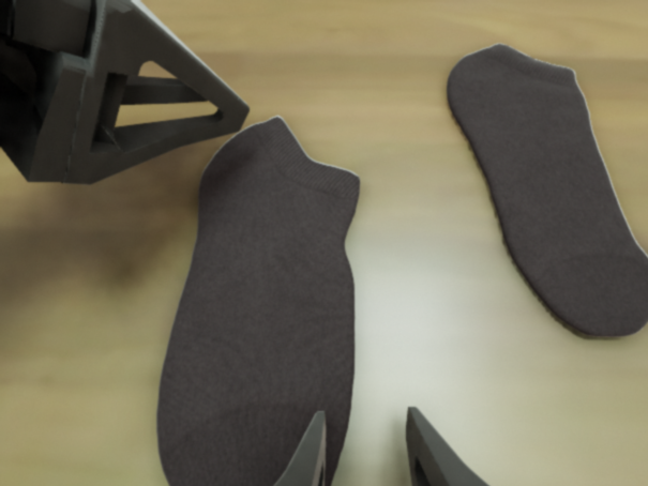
the dark sock at (587, 264) L-R distance from jaws (cm): 11.2 right
the spot at (481, 84) offset from gripper (L/R) (cm): 8.1 right
remaining fingertip advance to the dark sock at (587, 264) (cm): 5.9
lateral and vertical TCP move to the spot at (632, 42) (cm): 20.0 right and 15.7 up
forward distance from fingertips along the gripper's pointing direction to the spot at (632, 42) (cm): 18.6
the spot at (353, 445) alignment move from the gripper's centerline (cm): 0.4 left and 2.3 down
Wrist-cam up/down from the gripper's centerline toward the dark sock at (587, 264): up
the spot at (481, 84) vertical misalignment, end effector frame (cm): 12.6 up
